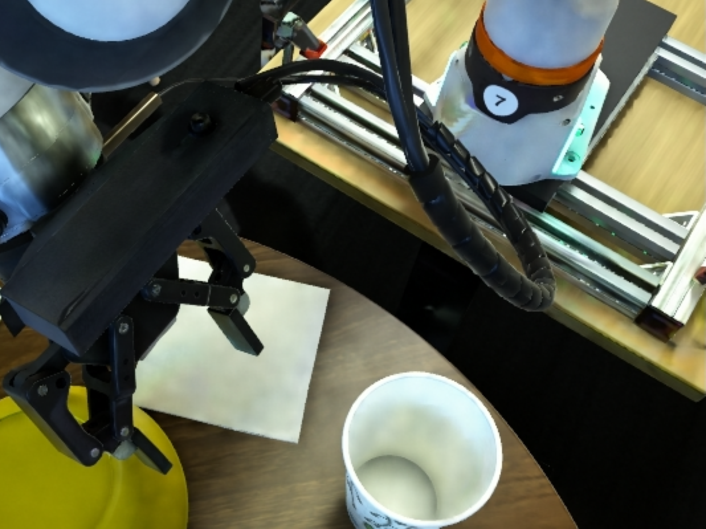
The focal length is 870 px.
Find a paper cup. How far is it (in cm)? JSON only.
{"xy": [435, 454], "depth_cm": 55.8}
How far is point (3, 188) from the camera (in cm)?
36.3
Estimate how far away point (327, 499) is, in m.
0.576
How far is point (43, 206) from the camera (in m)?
0.372
